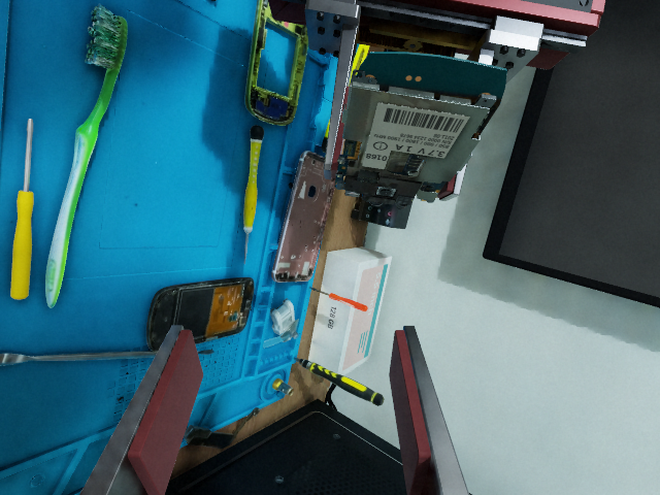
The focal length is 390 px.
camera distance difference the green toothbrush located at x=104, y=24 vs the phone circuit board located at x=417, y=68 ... 9.4 cm
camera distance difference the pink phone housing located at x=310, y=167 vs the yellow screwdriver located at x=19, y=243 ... 18.3 cm
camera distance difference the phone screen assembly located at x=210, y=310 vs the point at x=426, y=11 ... 16.6 cm
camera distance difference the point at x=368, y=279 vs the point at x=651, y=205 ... 12.7 cm
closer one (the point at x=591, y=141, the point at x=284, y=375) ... the point at x=591, y=141
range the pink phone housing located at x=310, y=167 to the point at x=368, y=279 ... 17.0 cm
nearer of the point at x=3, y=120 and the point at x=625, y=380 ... the point at x=3, y=120
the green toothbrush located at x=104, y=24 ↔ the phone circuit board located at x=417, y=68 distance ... 19.4 cm
